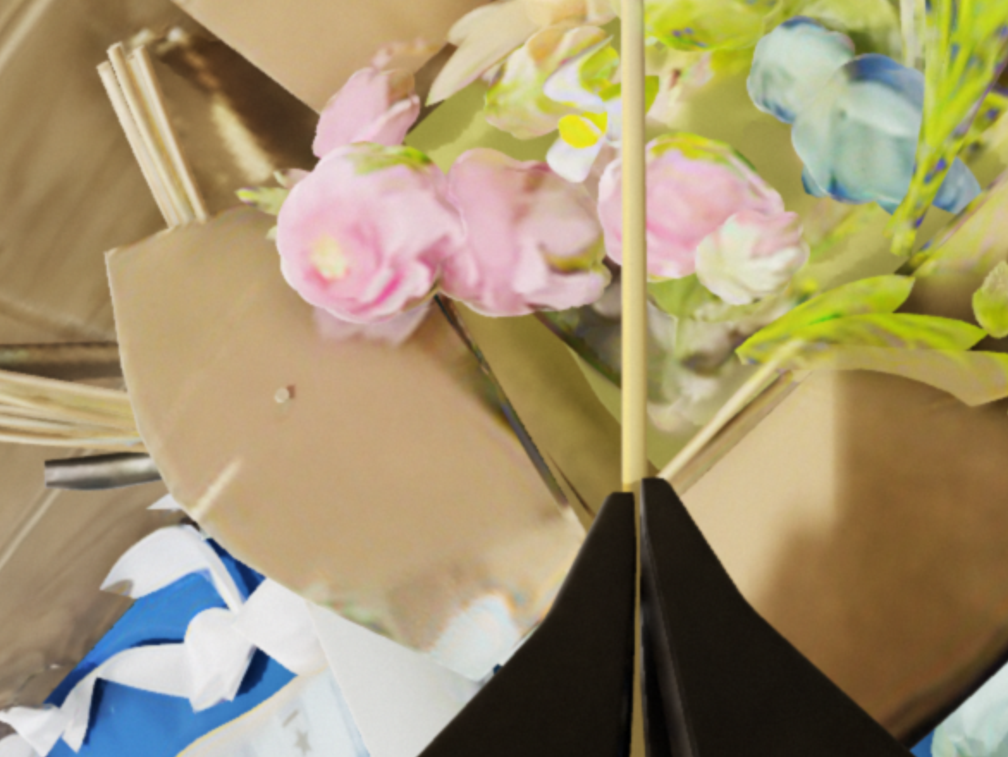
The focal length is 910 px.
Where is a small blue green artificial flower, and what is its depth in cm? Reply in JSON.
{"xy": [871, 152], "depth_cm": 19.4}
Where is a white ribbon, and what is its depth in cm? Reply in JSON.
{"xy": [274, 609], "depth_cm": 31.4}
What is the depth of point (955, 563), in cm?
14.7
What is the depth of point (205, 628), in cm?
37.9
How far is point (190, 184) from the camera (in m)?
0.246
